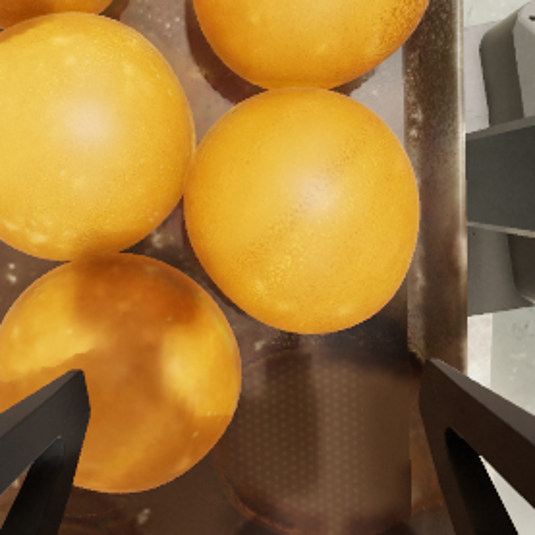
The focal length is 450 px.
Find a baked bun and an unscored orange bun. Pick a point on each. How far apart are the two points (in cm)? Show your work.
Baked bun: at (55, 140), depth: about 15.5 cm
Unscored orange bun: at (277, 188), depth: about 15.2 cm
Gap across the image: about 7.8 cm
Depth gap = 15.5 - 15.2 = 0.3 cm
Distance = sqrt(gap across the image^2 + depth gap^2) = sqrt(7.8^2 + 0.3^2) = 7.8 cm
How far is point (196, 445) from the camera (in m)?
0.172
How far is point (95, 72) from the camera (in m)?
0.159
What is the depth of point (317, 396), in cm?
22.2
